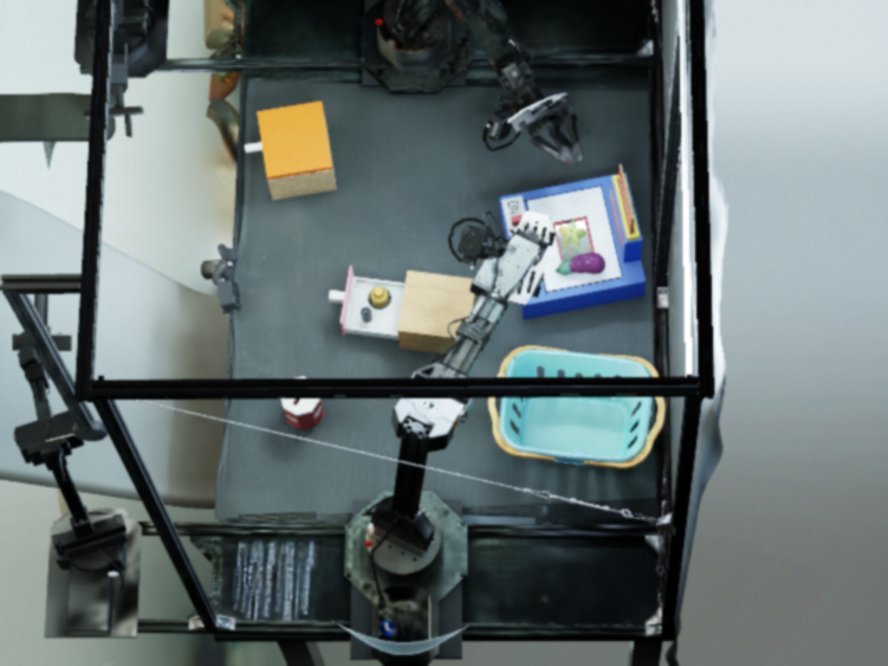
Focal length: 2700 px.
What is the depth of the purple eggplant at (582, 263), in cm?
462.0
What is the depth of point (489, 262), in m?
4.234
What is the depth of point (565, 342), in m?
4.629
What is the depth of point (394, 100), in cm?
479.4
